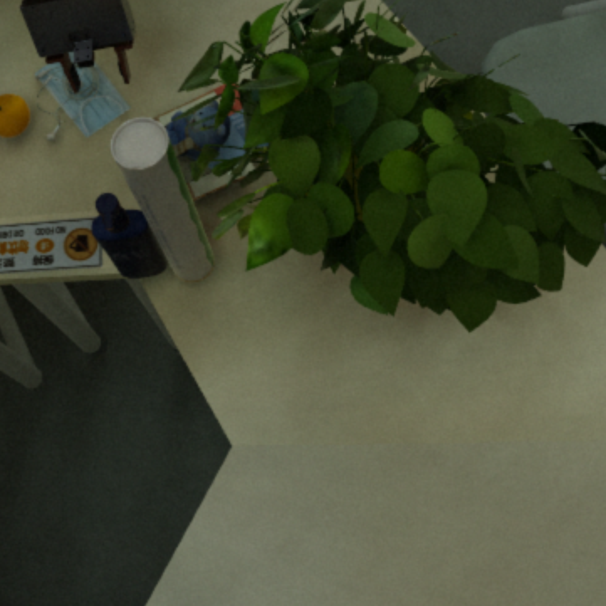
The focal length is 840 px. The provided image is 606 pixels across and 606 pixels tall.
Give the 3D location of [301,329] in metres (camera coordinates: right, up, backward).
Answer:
(-0.004, -0.038, -1.259)

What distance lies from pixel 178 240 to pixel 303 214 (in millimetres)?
217

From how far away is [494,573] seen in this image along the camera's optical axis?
1.153m

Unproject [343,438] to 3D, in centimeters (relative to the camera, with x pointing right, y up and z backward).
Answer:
(5.3, -18.6, -121.0)

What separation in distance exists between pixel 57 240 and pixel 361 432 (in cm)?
55.8

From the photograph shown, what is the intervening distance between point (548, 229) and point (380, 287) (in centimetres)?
20.6

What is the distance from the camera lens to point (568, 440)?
1.201 meters

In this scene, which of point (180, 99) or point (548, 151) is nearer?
point (548, 151)

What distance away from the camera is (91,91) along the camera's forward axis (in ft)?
4.560

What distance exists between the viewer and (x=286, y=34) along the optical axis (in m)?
1.420

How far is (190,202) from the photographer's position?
1.075 m

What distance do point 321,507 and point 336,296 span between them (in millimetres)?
301

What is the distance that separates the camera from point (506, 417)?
1.212 meters

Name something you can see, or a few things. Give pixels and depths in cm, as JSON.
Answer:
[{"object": "flat rectangular sign", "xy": [2, 244], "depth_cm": 132.0}, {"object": "green plant", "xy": [397, 214], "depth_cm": 92.7}]

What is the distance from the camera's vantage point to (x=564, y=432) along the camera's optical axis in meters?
1.204

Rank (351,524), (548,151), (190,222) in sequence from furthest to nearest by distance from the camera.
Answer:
(351,524), (190,222), (548,151)

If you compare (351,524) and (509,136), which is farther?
(351,524)

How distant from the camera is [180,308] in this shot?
50.23 inches
